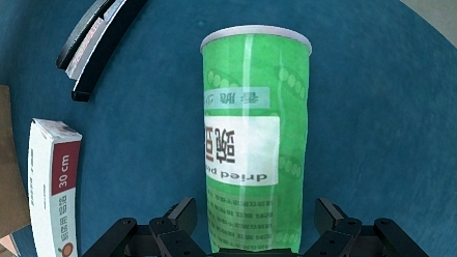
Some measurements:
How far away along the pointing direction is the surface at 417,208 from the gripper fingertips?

2.3 cm.

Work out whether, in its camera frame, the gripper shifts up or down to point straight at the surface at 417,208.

Down.

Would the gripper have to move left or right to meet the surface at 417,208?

Right.

